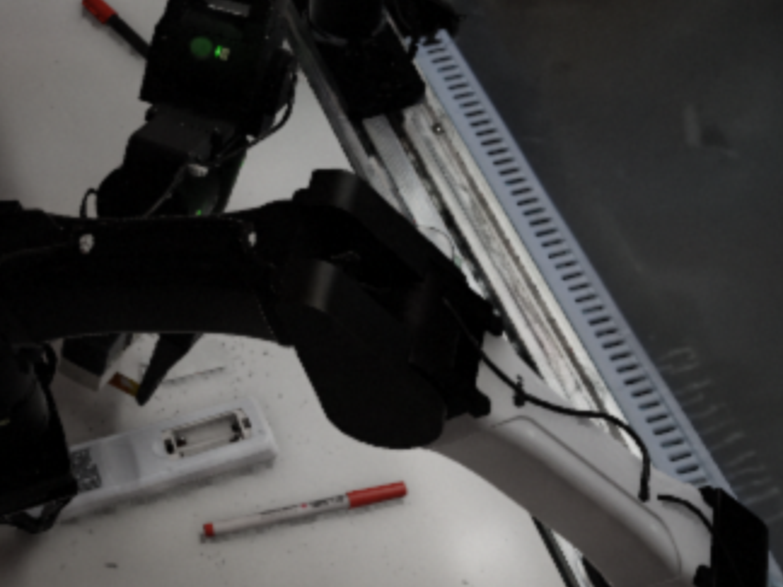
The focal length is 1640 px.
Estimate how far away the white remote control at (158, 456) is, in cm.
113.2
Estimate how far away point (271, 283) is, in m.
0.812
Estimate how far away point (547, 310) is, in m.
1.231
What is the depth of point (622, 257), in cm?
127.3
